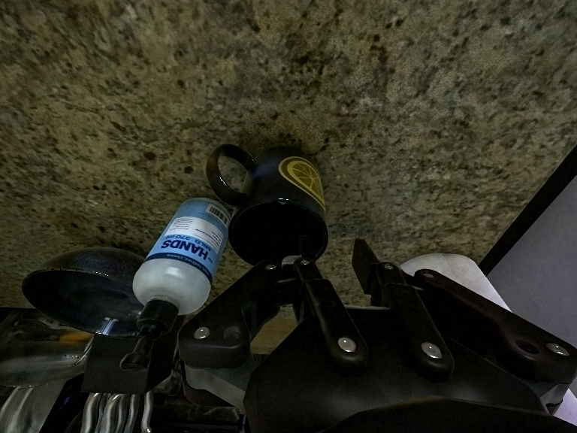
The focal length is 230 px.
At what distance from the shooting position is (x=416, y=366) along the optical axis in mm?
69

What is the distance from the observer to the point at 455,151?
24.3 cm

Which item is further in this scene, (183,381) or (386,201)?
(386,201)

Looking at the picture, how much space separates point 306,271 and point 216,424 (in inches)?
79.40

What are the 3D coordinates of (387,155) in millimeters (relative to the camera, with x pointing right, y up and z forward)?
(105, 65, 248)

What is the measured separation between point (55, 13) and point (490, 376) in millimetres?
339

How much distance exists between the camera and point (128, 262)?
310mm

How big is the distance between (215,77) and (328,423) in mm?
242

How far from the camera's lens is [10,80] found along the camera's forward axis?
0.703ft

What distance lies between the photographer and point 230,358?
0.241 feet

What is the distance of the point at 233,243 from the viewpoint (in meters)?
0.198

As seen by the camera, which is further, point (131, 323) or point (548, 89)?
point (131, 323)

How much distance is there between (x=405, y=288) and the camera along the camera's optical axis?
100 millimetres

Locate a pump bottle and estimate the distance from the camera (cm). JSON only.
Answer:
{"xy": [180, 274], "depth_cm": 20.0}

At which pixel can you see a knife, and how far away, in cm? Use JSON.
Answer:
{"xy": [146, 425], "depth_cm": 52.5}

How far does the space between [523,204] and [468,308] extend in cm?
27.9

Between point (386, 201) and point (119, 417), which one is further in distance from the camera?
point (119, 417)

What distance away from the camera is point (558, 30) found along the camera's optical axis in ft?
0.595

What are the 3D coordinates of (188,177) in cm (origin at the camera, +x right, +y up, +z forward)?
(-11.6, 4.6, 27.2)

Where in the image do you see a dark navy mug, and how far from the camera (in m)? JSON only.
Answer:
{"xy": [259, 200], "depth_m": 0.170}
